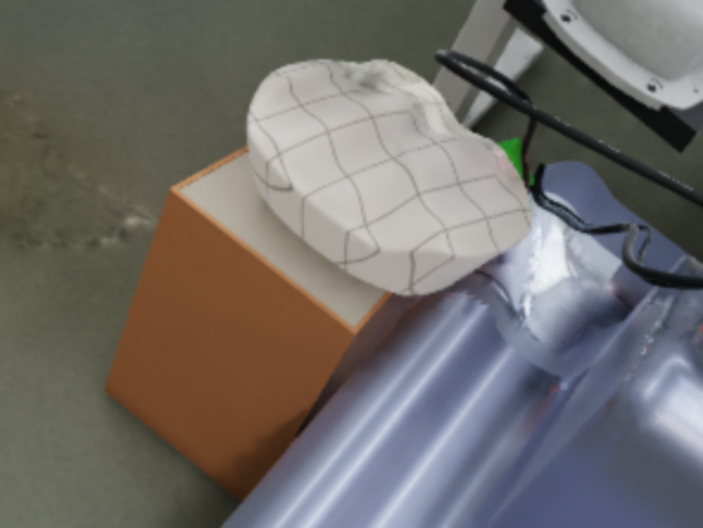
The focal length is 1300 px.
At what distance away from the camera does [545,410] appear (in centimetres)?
118.6

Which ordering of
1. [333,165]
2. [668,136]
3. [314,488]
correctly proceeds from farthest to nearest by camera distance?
[333,165] → [314,488] → [668,136]

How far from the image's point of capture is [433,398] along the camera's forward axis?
1.155 m

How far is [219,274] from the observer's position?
1.237 m

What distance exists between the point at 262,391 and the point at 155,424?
0.217m

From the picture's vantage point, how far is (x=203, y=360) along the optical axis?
134.3cm

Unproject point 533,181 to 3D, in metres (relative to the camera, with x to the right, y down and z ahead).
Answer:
(0.188, -0.085, 1.334)

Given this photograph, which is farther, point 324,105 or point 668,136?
point 324,105

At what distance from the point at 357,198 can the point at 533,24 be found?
0.252 m

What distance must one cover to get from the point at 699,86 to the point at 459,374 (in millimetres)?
374

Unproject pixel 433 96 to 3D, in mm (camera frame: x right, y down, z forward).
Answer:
(78, -159, 1226)

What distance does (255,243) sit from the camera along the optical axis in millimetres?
1197

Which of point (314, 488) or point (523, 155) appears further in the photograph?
point (523, 155)

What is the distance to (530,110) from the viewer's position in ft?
2.683

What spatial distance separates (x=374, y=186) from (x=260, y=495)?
0.920 feet

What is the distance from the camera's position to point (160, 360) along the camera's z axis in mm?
1390

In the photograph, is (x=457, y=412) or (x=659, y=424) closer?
(x=659, y=424)

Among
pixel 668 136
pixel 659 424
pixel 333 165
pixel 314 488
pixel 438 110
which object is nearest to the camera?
pixel 659 424

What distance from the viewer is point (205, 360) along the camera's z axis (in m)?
1.340

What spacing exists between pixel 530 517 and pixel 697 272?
22.3 centimetres

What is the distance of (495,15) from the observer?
163.3 cm

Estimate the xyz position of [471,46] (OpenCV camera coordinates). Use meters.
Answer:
(0.156, -0.284, 1.684)

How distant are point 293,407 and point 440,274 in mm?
244
